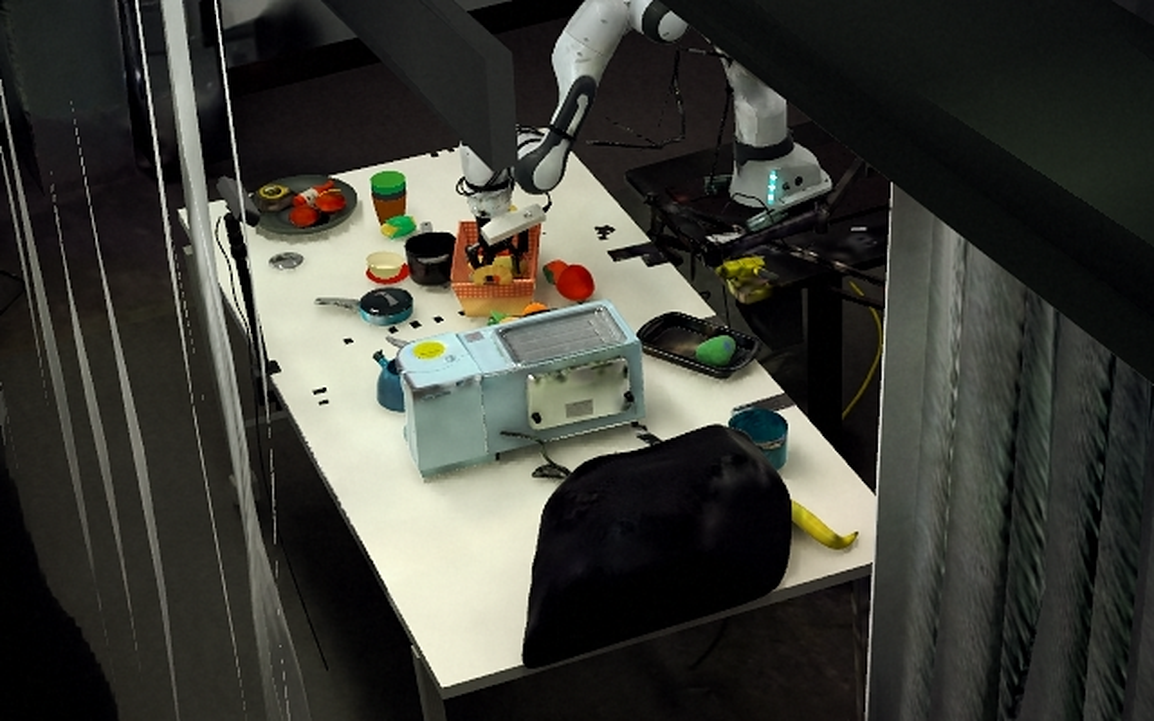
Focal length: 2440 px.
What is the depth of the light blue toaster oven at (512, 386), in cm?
465.9
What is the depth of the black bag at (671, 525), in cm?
451.4
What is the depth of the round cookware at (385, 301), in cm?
511.5
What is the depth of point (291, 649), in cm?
377.3
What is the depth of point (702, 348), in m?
4.883
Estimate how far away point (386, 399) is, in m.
4.805
